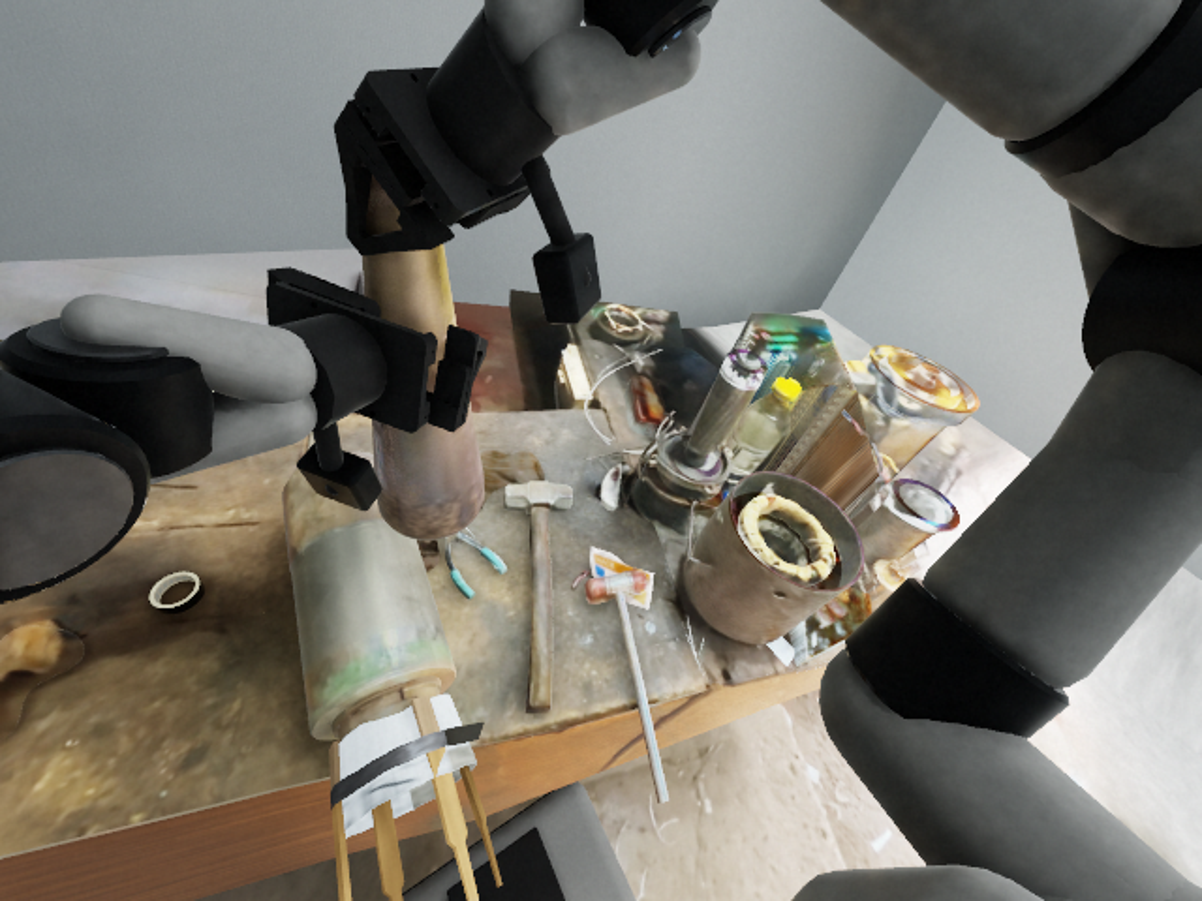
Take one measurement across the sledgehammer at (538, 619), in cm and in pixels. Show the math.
True size ≈ 31.5 cm
Endpoints: (538, 480), (538, 712)
Size in pixels = 712 − 480 = 232 px
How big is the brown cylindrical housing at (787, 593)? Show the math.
True size ≈ 26.2 cm
Endpoints: (734, 487), (818, 655)
Size in pixels = √((818 − 734)² + (655 − 487)²) = 188 px
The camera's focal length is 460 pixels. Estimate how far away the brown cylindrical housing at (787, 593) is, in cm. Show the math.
Depth = focal length × true size / size in pixels = 460 × 26.2 / 188 = 64.1 cm
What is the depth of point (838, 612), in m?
0.677
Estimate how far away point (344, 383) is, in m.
0.243
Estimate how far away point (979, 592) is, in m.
0.240
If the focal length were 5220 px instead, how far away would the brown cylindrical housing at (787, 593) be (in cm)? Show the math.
Depth = focal length × true size / size in pixels = 5220 × 26.2 / 188 = 727.5 cm
